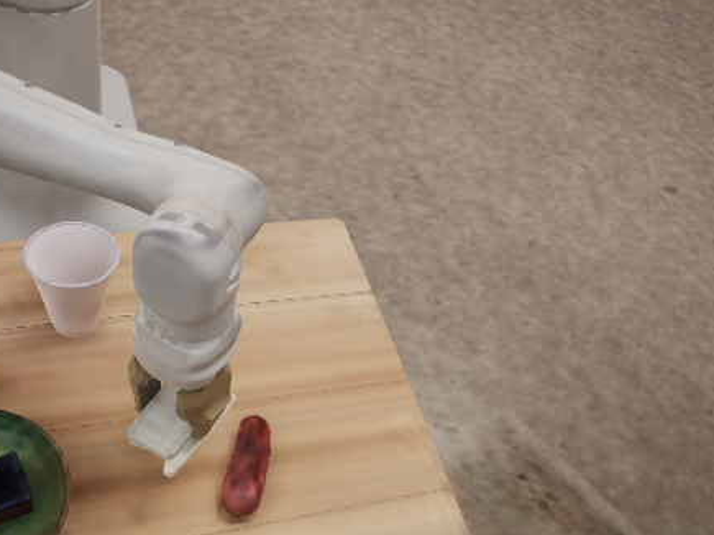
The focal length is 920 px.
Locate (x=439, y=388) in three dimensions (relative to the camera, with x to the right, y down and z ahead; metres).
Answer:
(0.156, 0.230, 1.749)

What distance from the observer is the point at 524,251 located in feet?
6.784

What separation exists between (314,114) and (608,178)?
759 millimetres

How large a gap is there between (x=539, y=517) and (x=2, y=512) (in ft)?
3.203

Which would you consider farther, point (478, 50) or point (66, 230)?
point (478, 50)

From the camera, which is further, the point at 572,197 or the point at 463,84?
the point at 463,84

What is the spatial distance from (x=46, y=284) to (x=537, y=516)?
96.5 centimetres

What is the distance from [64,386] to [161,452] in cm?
21.3

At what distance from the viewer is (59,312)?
1067 mm

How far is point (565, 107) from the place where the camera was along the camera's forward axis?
2515 mm

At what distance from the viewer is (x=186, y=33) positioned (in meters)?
2.412

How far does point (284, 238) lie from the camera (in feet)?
4.267

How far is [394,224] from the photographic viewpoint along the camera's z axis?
2050mm

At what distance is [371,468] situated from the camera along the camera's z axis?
3.492ft

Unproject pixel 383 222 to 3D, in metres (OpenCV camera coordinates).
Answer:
(0.059, -0.100, 2.047)

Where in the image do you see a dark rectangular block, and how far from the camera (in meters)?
[9,484], 0.915 meters

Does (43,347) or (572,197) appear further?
(572,197)

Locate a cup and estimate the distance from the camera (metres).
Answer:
(68, 265), 1.108 metres

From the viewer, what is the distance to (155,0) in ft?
8.176
